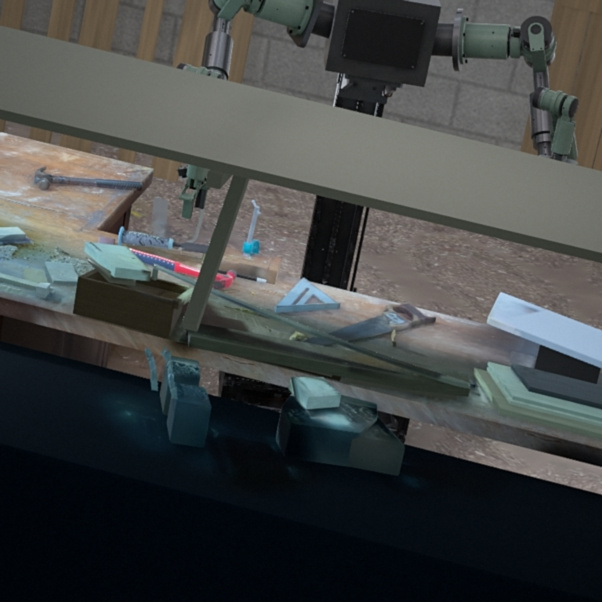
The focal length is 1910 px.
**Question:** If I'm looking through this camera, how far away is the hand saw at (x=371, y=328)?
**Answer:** 15.0 feet

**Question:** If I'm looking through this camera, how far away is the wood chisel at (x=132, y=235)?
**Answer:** 15.6 feet

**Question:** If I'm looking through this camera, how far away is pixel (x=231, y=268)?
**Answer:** 15.5 feet

